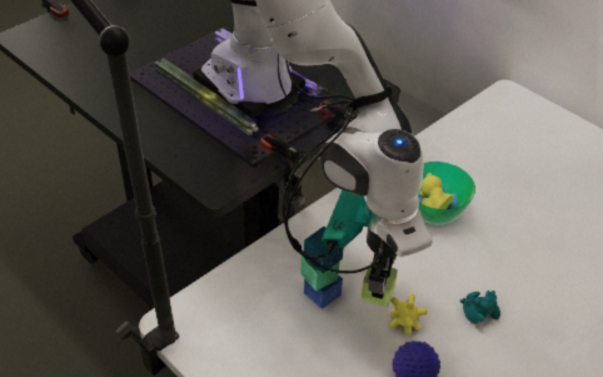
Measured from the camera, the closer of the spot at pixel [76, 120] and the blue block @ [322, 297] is the blue block @ [322, 297].
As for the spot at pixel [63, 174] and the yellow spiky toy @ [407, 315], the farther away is the spot at pixel [63, 174].
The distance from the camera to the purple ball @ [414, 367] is 5 ft.
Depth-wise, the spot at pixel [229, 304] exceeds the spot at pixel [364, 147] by 1 ft.
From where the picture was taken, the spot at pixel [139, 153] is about 4 ft away.
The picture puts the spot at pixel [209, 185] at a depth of 5 ft.
